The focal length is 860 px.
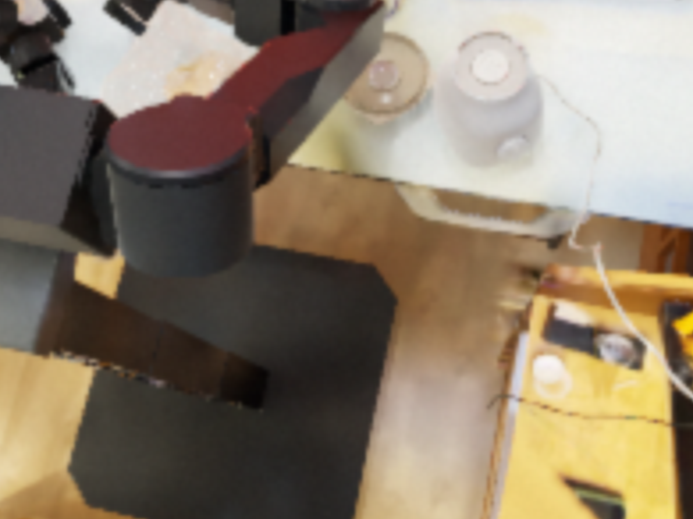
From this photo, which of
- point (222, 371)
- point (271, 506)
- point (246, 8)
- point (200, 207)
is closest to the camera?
point (200, 207)

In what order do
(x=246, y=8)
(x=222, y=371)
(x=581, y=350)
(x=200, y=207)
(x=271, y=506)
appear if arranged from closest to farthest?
(x=200, y=207), (x=246, y=8), (x=581, y=350), (x=222, y=371), (x=271, y=506)

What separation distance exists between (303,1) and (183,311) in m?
1.03

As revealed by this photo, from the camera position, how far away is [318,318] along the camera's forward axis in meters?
1.81

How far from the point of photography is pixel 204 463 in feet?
5.82

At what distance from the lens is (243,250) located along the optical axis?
2.411ft

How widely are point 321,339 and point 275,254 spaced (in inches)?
8.30

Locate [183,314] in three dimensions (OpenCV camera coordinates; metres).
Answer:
(-0.352, 0.118, 1.847)

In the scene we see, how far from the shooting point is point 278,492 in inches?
68.67

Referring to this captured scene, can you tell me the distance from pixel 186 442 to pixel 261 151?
1.15 meters

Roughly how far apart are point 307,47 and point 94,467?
122.3 cm

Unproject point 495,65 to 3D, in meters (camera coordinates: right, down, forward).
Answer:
(0.190, -0.249, 1.106)

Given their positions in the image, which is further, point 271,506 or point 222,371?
point 271,506

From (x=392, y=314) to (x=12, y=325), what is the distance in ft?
3.59

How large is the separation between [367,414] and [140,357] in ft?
2.54

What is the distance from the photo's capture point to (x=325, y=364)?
5.877 ft

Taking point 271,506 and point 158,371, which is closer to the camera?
point 158,371

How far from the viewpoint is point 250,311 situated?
6.015 feet

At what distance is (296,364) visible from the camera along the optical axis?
5.897ft

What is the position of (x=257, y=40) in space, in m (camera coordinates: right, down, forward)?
(-0.108, -0.262, 1.027)

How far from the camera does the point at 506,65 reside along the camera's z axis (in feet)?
3.62

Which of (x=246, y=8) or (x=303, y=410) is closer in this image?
(x=246, y=8)

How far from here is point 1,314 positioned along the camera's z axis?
2.578 feet
